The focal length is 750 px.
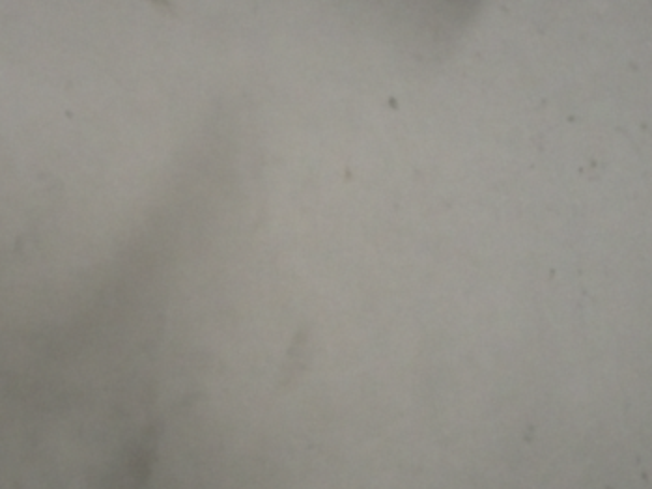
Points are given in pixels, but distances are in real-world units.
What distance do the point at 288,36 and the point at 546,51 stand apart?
0.111 m

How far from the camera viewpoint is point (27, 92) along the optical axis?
21.6 centimetres

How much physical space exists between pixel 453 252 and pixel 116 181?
0.393 feet

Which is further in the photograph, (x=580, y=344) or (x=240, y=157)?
(x=580, y=344)

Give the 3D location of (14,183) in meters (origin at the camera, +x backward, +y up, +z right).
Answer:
(-0.212, 0.017, -0.089)

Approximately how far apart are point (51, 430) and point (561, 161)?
0.208 meters

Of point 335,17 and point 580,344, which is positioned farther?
point 580,344

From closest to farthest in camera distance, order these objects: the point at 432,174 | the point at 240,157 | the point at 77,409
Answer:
the point at 77,409
the point at 240,157
the point at 432,174

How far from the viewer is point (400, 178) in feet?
0.871

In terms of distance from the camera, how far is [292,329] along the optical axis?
0.796 feet

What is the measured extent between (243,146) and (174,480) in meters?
0.105

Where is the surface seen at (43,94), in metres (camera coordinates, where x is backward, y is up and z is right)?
(-0.218, 0.044, -0.082)

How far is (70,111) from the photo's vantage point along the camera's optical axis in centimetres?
22.1

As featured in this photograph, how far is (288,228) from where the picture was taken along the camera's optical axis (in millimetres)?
246

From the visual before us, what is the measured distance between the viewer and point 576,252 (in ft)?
0.968

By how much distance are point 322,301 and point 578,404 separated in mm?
112

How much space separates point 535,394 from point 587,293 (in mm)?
46

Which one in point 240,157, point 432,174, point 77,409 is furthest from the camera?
point 432,174

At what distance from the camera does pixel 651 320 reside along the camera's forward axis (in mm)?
307

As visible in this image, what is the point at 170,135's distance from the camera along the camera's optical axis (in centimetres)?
23.3

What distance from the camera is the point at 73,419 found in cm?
21.3

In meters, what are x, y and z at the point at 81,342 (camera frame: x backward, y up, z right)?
(-0.215, -0.028, -0.070)

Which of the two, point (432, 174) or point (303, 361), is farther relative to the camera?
point (432, 174)
